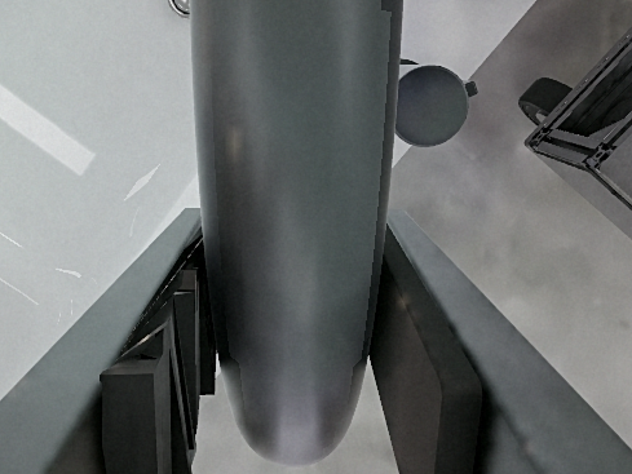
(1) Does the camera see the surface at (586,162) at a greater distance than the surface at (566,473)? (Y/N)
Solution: Y
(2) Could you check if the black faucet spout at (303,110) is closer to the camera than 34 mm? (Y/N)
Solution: N
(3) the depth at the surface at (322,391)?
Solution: 67 mm
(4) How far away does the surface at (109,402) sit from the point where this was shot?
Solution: 38 mm
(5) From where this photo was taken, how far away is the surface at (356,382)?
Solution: 73 mm
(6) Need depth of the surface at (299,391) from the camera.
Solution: 66 mm
